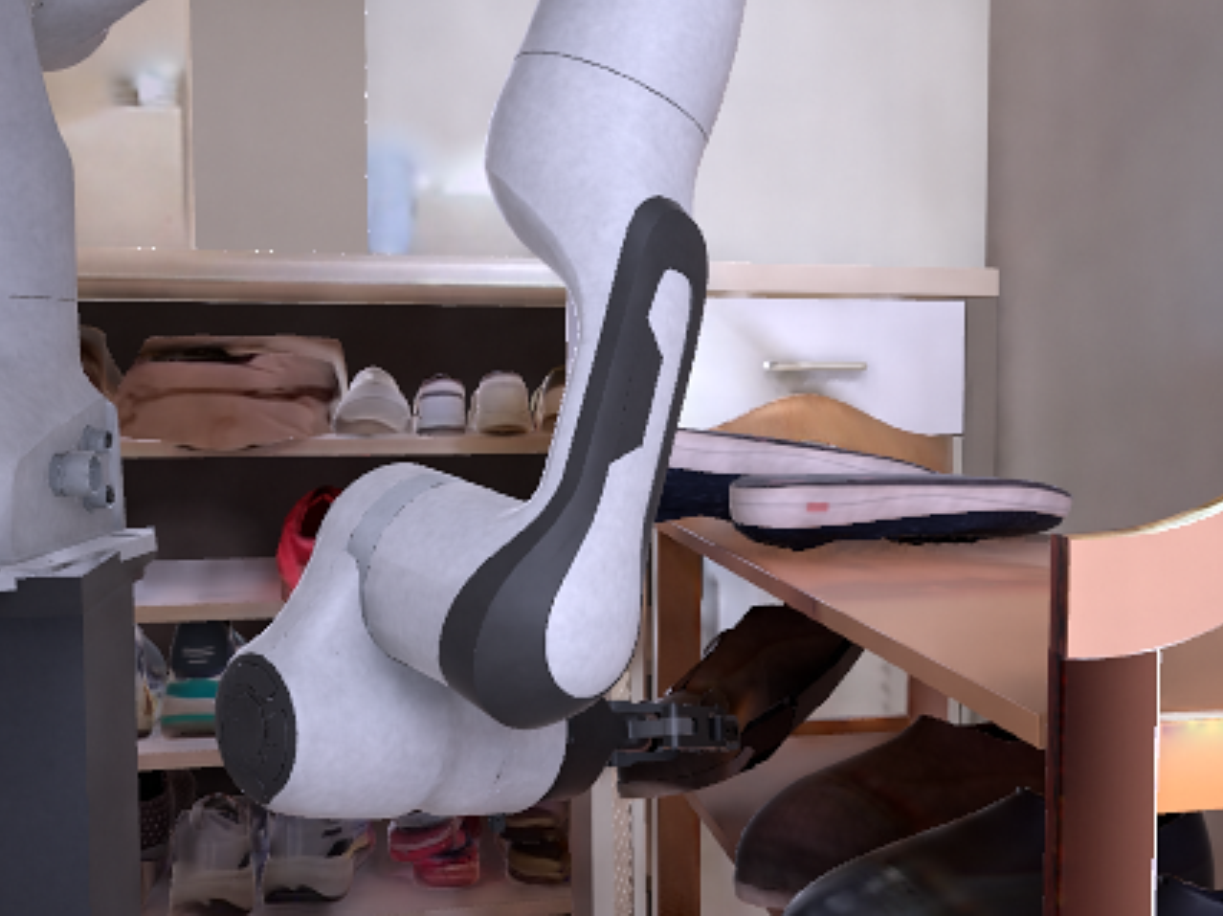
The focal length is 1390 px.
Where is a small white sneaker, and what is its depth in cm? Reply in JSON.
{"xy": [434, 409], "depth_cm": 147.0}
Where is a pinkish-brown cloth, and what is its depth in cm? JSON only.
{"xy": [167, 377], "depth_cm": 139.5}
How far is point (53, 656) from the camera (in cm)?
71.7
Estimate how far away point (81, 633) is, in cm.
71.9
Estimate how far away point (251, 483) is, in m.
1.72
